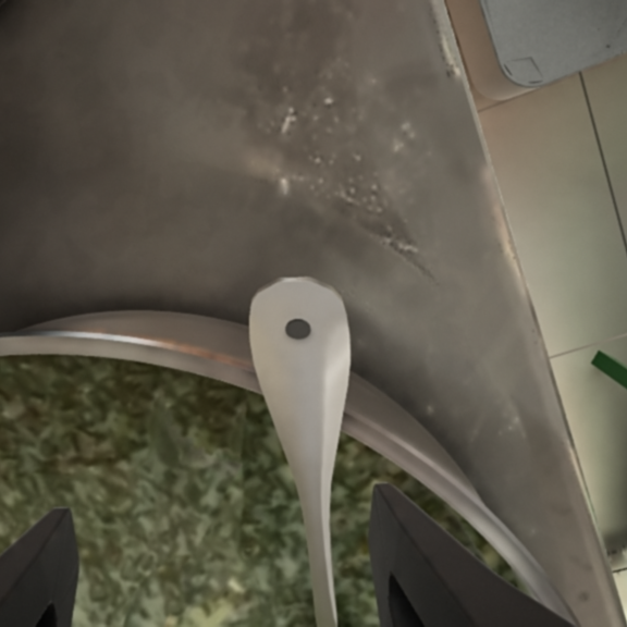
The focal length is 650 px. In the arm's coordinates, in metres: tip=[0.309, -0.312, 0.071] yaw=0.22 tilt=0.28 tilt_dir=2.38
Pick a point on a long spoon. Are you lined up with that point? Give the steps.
Long spoon: at (311, 388)
Where the gripper would land: (271, 375)
Error right in the image ≈ 0.011 m
Error up in the image ≈ -0.004 m
Image right, in the arm's axes = (cos(yaw), sin(yaw)) = (cos(0.22), sin(0.22)) = (0.976, 0.218)
Image up, in the arm's axes = (-sin(yaw), cos(yaw)) = (-0.218, 0.976)
Move = error right × image right + error up × image up = 0.011 × (0.976, 0.218) + (-0.004) × (-0.218, 0.976) = (0.012, -0.002) m
Target = tip + move = (0.309, -0.312) + (0.012, -0.002) = (0.321, -0.314) m
Distance to move = √(0.012² + (-0.002)²) = 0.012 m
Lined up (within 0.02 m)? 0.012 < 0.02, so yes
